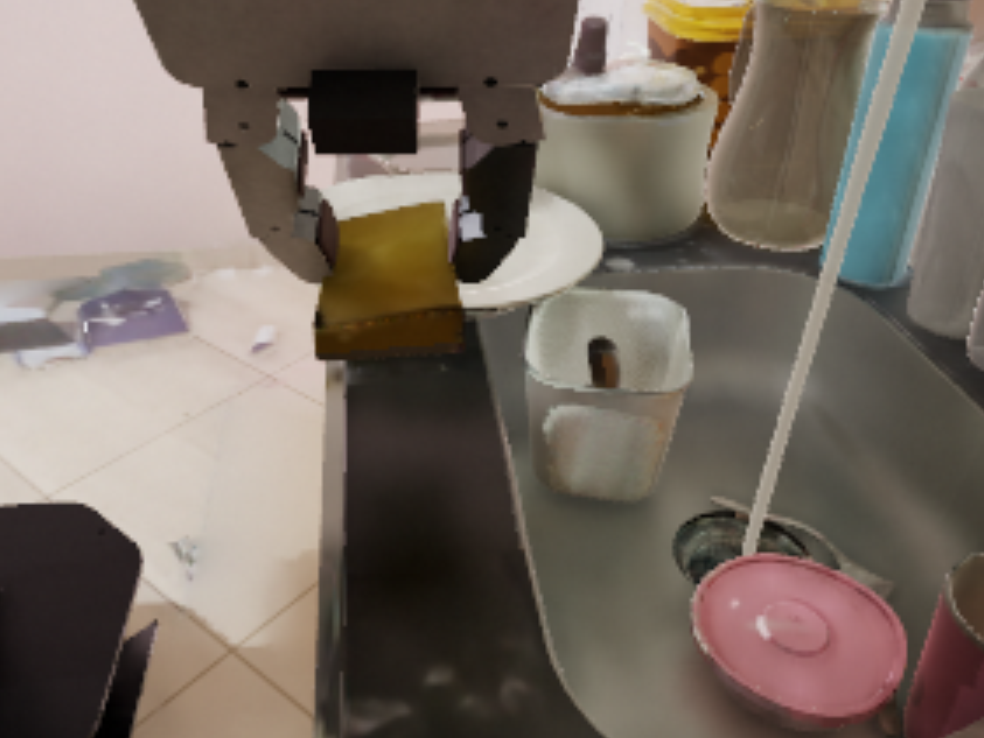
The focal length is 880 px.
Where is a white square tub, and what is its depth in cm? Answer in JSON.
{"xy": [600, 438], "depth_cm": 59.0}
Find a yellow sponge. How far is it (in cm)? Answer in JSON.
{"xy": [369, 285], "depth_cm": 47.0}
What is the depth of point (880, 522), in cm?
60.7
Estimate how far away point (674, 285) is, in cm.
73.5
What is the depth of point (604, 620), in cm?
53.8
